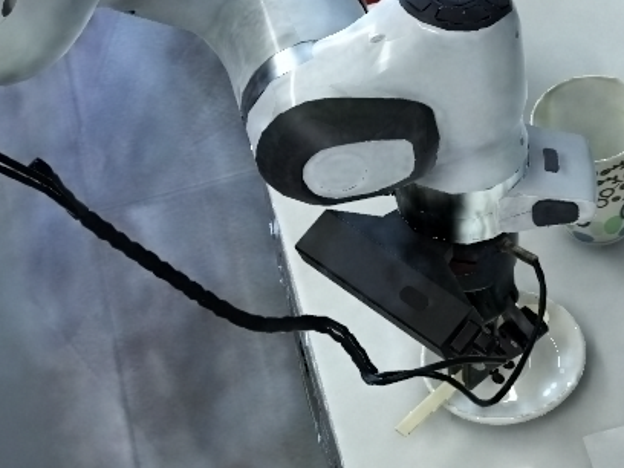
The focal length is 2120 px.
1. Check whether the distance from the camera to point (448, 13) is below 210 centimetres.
yes
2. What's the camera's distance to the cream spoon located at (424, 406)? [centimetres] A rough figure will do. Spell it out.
one hundred fifty centimetres
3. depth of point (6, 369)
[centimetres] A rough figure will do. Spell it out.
two hundred seventy-four centimetres
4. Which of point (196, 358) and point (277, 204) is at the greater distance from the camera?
point (196, 358)
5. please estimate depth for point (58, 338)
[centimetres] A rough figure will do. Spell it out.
two hundred seventy-six centimetres
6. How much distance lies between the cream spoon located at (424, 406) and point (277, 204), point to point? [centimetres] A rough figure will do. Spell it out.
twenty-six centimetres
